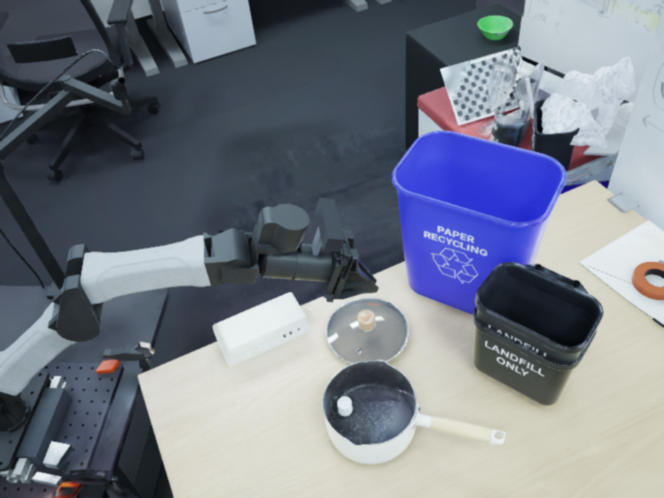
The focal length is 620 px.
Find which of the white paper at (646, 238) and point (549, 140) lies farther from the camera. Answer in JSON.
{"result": "point (549, 140)"}
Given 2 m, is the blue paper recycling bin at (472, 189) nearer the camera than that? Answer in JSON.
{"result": true}
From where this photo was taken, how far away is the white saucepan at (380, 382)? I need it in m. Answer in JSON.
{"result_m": 1.17}
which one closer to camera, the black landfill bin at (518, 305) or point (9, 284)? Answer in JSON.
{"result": "black landfill bin at (518, 305)"}
